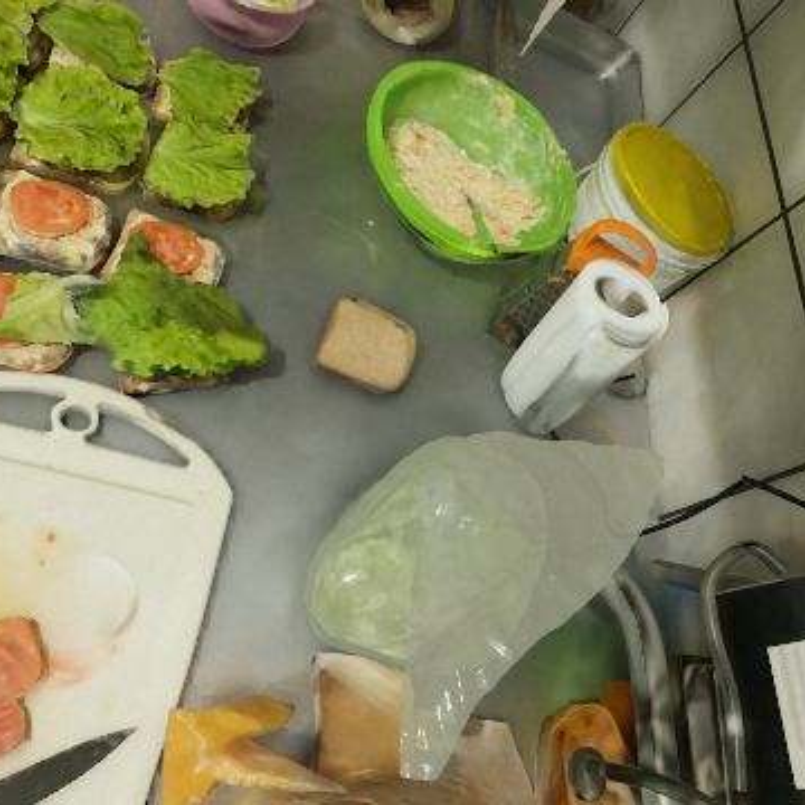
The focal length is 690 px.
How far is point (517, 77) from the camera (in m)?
1.063
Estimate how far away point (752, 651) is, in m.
0.487
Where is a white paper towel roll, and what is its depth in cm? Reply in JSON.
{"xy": [578, 347], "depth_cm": 65.6}
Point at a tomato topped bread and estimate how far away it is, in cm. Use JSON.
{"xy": [215, 269], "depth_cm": 67.6}
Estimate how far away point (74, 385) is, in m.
0.583
